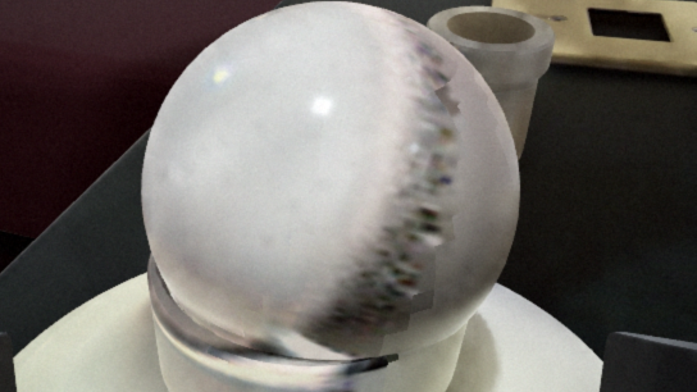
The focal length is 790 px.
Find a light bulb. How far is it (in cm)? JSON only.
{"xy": [260, 219], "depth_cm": 9.8}
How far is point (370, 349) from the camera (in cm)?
10.7
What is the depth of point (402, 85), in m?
0.10
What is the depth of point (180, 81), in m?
0.12
